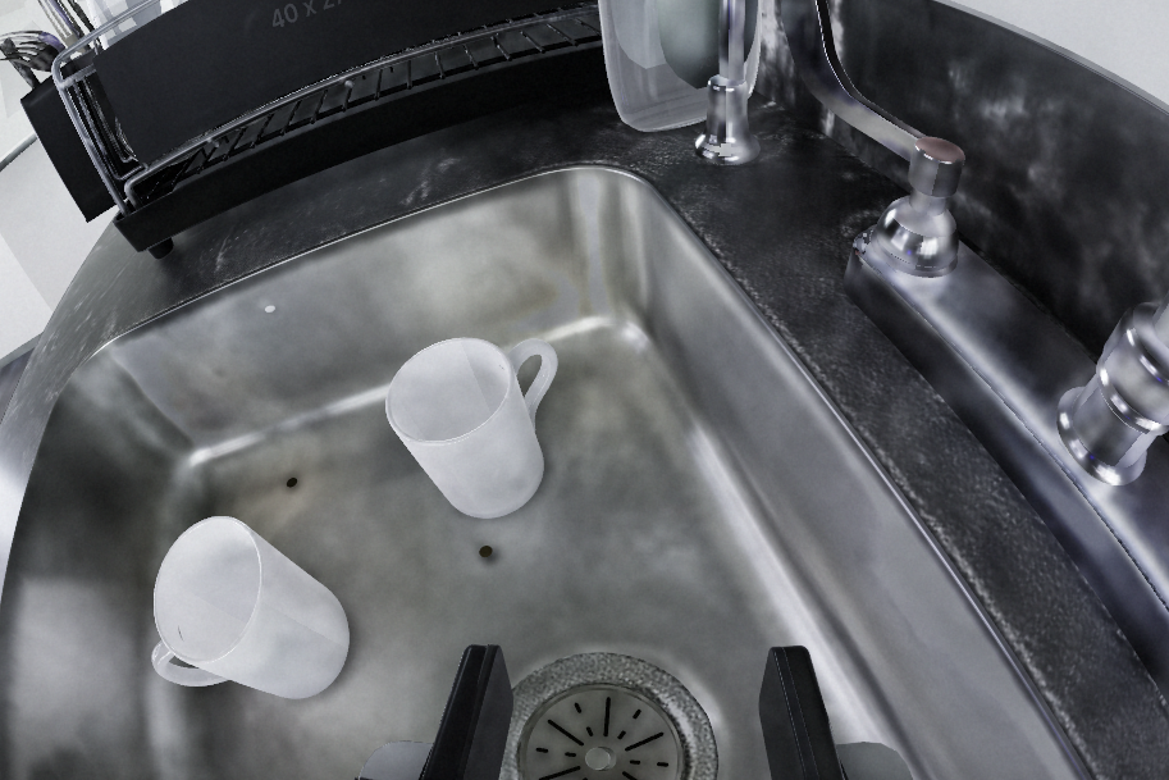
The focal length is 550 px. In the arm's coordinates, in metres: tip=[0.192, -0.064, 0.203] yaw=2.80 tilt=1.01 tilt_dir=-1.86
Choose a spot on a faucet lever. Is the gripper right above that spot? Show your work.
Faucet lever: at (808, 8)
Spot straight below the gripper: (664, 719)
Error right in the image ~ 0.075 m
Error up in the image ~ 0.212 m
Image right, in the arm's axes = (cos(yaw), sin(yaw)) = (cos(2.80), sin(2.80)) = (-0.942, 0.335)
Image up, in the arm's axes = (-sin(yaw), cos(yaw)) = (-0.335, -0.942)
Move = error right * image right + error up * image up = 0.075 * (-0.942, 0.335) + 0.212 * (-0.335, -0.942) = (-0.142, -0.175) m
Goal = tip + move = (0.192, -0.064) + (-0.142, -0.175) = (0.050, -0.239) m
Distance to move = sqrt((-0.142)**2 + (-0.175)**2) = 0.225 m
Lined up (within 0.02 m)? 0.225 >= 0.02, so no
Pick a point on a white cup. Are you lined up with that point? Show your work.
White cup: at (489, 447)
Spot straight below the gripper: (664, 719)
Error right in the image ~ -0.080 m
Error up in the image ~ 0.119 m
Image right, in the arm's axes = (cos(yaw), sin(yaw)) = (cos(2.80), sin(2.80)) = (-0.942, 0.335)
Image up, in the arm's axes = (-sin(yaw), cos(yaw)) = (-0.335, -0.942)
Move = error right * image right + error up * image up = -0.080 * (-0.942, 0.335) + 0.119 * (-0.335, -0.942) = (0.035, -0.139) m
Goal = tip + move = (0.192, -0.064) + (0.035, -0.139) = (0.227, -0.203) m
Distance to move = sqrt(0.035**2 + (-0.139)**2) = 0.143 m
Lined up (within 0.02 m)? 0.143 >= 0.02, so no
